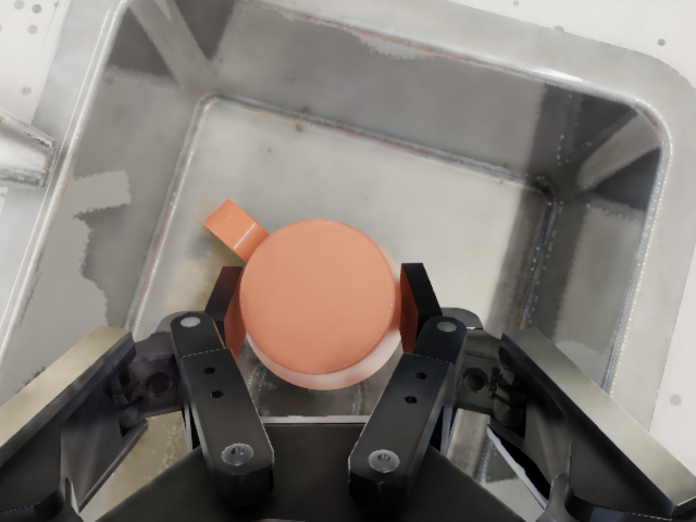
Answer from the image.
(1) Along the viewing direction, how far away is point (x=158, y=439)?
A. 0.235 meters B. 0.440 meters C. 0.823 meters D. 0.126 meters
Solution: A. 0.235 meters
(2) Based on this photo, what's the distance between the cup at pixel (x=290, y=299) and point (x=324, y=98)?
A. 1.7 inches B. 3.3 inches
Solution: B. 3.3 inches
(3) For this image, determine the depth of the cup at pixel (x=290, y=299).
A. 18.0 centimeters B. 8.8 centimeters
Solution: A. 18.0 centimeters
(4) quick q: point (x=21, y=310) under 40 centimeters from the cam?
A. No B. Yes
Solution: B. Yes
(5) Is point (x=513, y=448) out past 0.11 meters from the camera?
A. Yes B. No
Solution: A. Yes
